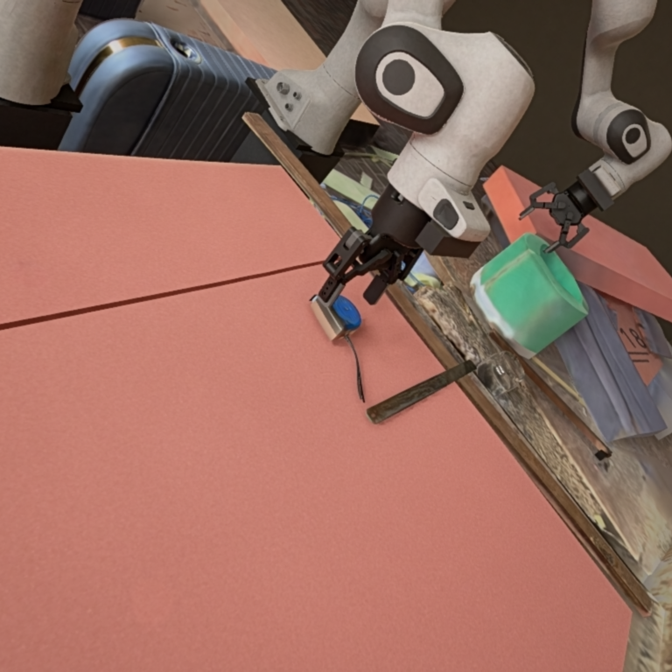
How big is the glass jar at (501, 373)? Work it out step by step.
True span: about 7.6 cm
Opposite edges: (490, 356), (512, 389)
Apparent span = sqrt((512 - 490)^2 + (389 - 356)^2) = 40 px
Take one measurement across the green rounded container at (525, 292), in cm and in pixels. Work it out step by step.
True span: about 22.8 cm
Opposite edges: (497, 255), (559, 336)
Apparent span = sqrt((559 - 497)^2 + (336 - 255)^2) = 102 px
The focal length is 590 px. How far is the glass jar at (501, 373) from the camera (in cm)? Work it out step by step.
Distance from the camera = focal length * true span / apparent span = 590 * 7.6 / 40 = 112.1 cm
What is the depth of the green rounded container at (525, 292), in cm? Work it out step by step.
Distance from the camera = focal length * true span / apparent span = 590 * 22.8 / 102 = 131.9 cm
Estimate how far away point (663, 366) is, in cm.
182.4
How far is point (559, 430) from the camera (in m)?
1.27
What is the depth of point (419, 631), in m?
0.55
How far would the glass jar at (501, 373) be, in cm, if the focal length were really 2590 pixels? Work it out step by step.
Distance from the camera = focal length * true span / apparent span = 2590 * 7.6 / 40 = 492.1 cm
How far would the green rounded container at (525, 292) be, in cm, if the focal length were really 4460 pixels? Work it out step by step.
Distance from the camera = focal length * true span / apparent span = 4460 * 22.8 / 102 = 996.9 cm
